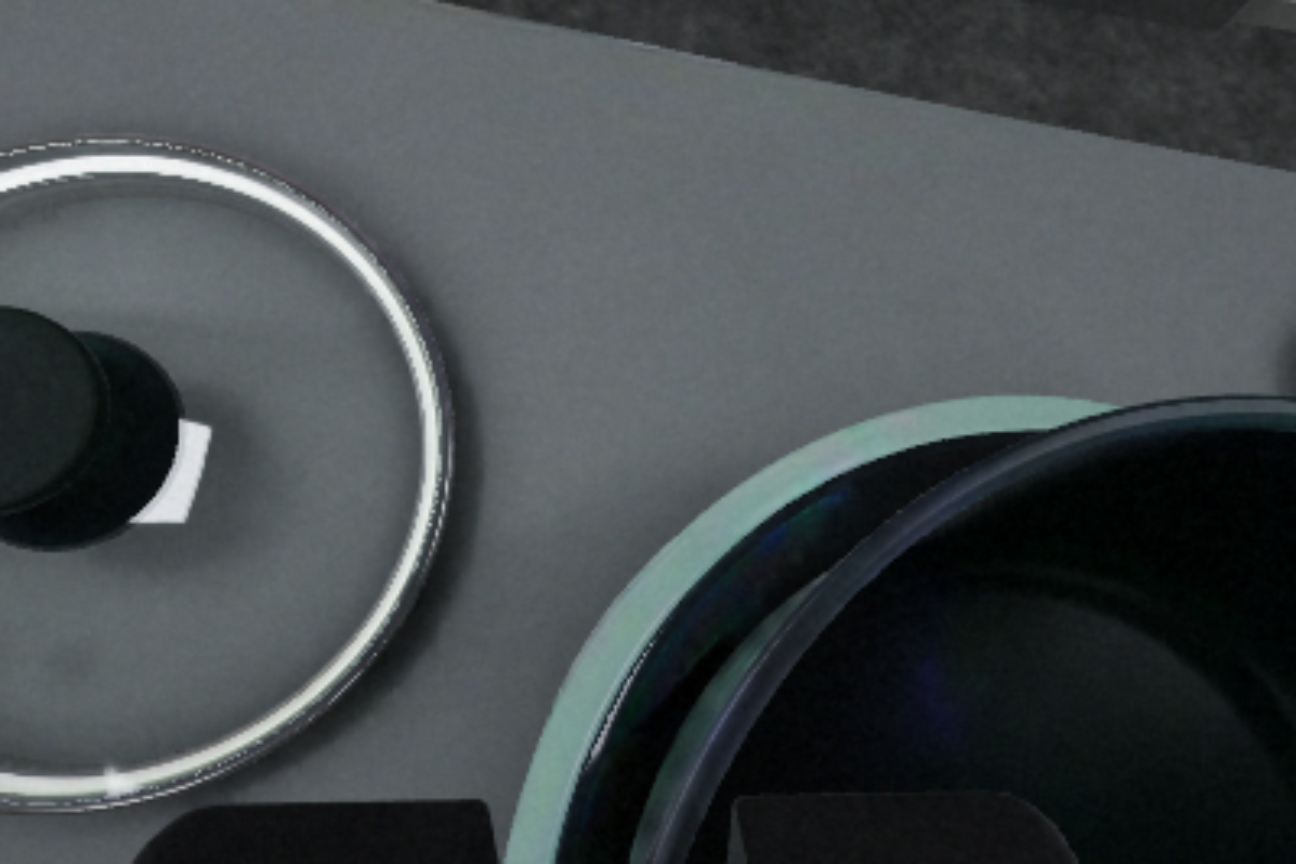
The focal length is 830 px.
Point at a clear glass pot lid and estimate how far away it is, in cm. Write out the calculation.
Pixel: (170, 469)
Opposite edges: (76, 136), (76, 815)
Size in the image = 815 - 136 = 679 px
Actual size ≈ 19.6 cm
Distance from the camera = focal length * actual size / size in the image = 830 * 19.6 / 679 = 24.0 cm
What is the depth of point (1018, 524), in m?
0.187
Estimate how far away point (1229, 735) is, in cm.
20.1
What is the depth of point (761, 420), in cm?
28.0
